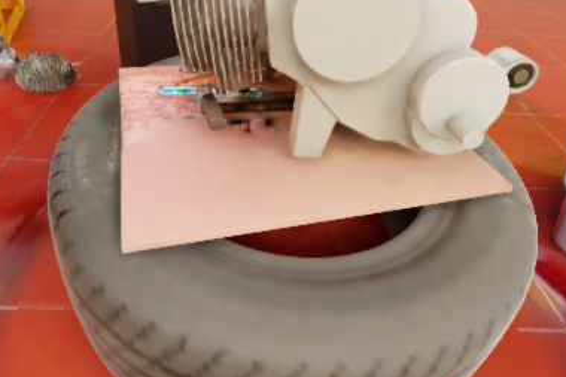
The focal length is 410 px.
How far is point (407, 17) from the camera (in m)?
0.372
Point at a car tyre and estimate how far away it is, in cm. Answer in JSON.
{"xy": [286, 373], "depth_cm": 31.5}
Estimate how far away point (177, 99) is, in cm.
57.5
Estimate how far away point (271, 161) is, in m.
0.479
